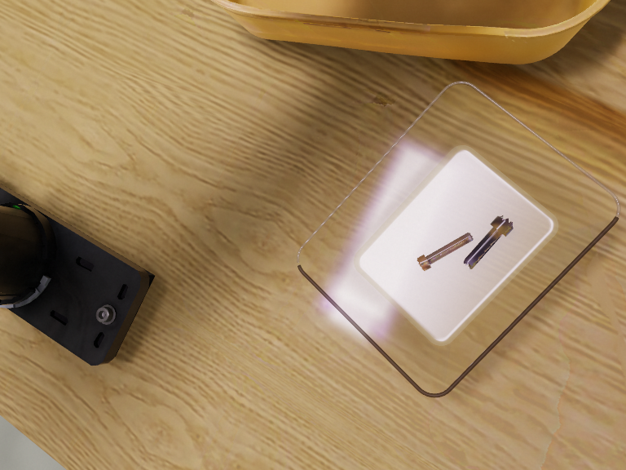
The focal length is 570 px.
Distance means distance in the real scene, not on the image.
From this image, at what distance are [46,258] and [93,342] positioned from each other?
64mm

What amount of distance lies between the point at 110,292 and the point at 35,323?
0.062 metres

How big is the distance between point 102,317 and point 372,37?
0.241 m

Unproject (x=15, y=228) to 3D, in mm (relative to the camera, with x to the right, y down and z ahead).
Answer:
(-189, -4, 361)

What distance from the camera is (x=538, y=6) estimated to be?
1.107 ft

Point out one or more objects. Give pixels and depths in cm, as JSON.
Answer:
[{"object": "clear rectangular slab", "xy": [492, 167], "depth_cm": 33.5}, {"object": "bolt", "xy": [423, 259], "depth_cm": 33.3}]

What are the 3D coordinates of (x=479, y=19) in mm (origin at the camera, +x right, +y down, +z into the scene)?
(102, -131, 346)

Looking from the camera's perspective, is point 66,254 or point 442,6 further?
point 66,254

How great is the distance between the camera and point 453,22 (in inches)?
13.81

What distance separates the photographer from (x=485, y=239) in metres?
0.325

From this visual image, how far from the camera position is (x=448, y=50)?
0.327 m

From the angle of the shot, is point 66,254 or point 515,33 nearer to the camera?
point 515,33

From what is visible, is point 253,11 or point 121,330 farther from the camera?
point 121,330

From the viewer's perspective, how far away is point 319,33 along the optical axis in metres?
0.342

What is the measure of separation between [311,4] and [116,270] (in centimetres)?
21.8

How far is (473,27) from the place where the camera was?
0.940 ft

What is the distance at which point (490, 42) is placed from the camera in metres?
0.300

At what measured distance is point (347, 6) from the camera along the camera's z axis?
372 mm
